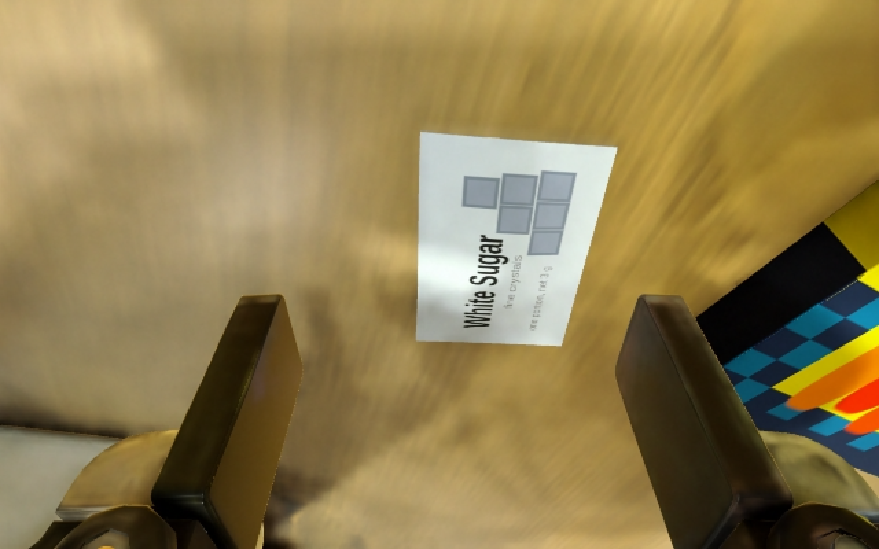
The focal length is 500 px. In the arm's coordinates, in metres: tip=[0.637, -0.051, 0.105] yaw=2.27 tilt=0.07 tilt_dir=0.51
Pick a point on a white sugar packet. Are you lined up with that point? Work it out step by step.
White sugar packet: at (486, 198)
Where the gripper would land: (457, 258)
Error right in the picture ≈ 0.006 m
Error up in the picture ≈ 0.015 m
Picture right, in the arm's axes = (cos(yaw), sin(yaw)) = (cos(2.27), sin(2.27)) = (-0.644, 0.765)
Picture up, in the arm's axes = (-sin(yaw), cos(yaw)) = (-0.765, -0.644)
Move = error right · picture right + error up · picture up = 0.006 · (-0.644, 0.765) + 0.015 · (-0.765, -0.644) = (-0.015, -0.005) m
Goal = tip + move = (0.637, -0.051) + (-0.015, -0.005) = (0.622, -0.056) m
Distance to move = √((-0.015)² + (-0.005)²) = 0.016 m
Lined up (within 0.02 m)? 0.016 < 0.02, so yes
